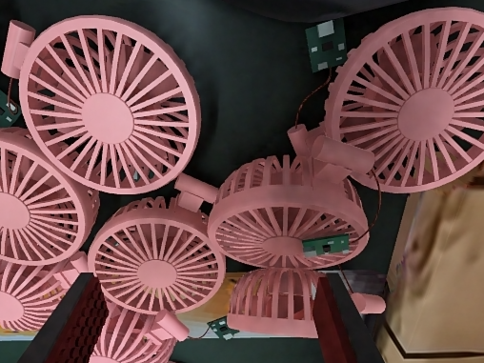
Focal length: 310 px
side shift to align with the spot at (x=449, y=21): Right: 104 mm
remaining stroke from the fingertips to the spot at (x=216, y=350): 96 mm
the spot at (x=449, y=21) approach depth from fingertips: 56 mm
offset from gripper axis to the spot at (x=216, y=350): Left: 9 mm, then down: 205 mm
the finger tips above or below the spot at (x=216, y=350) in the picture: Above
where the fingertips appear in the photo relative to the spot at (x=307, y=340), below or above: Above
